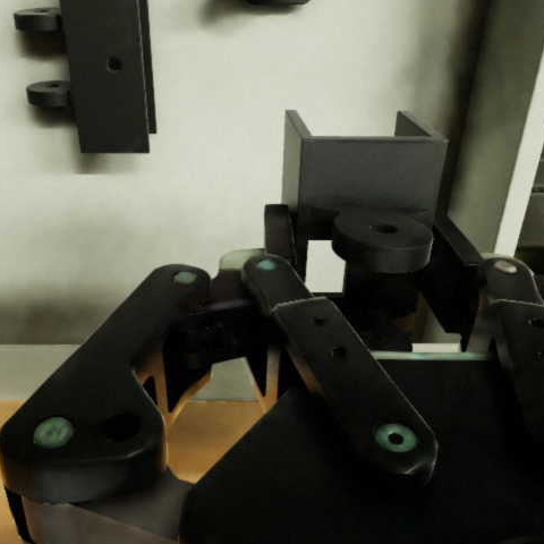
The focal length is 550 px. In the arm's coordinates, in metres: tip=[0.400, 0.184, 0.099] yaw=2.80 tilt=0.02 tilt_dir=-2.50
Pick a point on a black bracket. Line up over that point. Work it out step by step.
Black bracket: pixel (115, 41)
Going straight down, the gripper lands at: (304, 132)
Error right in the picture ≈ -0.084 m
Error up in the picture ≈ 0.045 m
Picture right, in the arm's axes = (cos(yaw), sin(yaw)) = (cos(2.80), sin(2.80)) = (-0.942, 0.335)
Picture up, in the arm's axes = (-sin(yaw), cos(yaw)) = (-0.335, -0.942)
Move = error right · picture right + error up · picture up = -0.084 · (-0.942, 0.335) + 0.045 · (-0.335, -0.942) = (0.064, -0.071) m
New position = tip + move = (0.400, 0.184) + (0.064, -0.071) = (0.464, 0.113) m
Length of the move = √(0.064² + (-0.071)²) = 0.096 m
Lined up before moving (within 0.02 m)? 0.096 ≥ 0.02, so no
